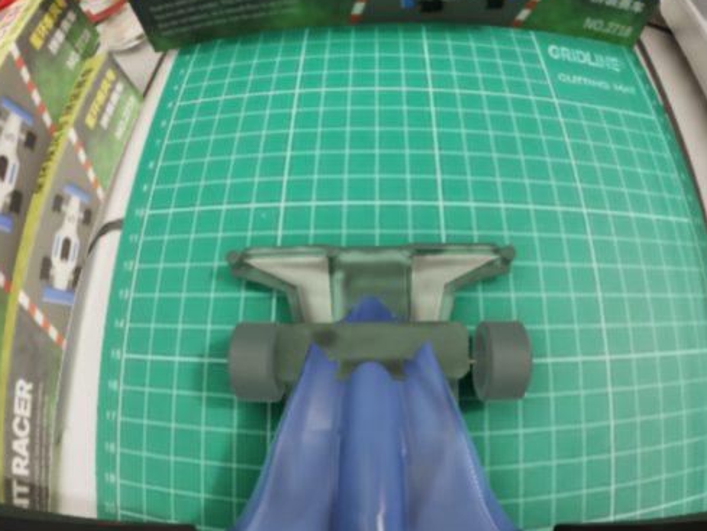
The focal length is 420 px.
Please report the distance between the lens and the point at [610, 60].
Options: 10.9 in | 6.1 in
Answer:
6.1 in
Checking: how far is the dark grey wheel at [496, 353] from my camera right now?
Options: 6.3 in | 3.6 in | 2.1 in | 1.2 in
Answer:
3.6 in
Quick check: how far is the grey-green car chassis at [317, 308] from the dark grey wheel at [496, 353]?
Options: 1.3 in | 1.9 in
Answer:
1.9 in
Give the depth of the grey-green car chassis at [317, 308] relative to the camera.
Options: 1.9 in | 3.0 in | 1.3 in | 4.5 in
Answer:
4.5 in
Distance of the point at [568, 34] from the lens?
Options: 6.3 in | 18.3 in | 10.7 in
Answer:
6.3 in
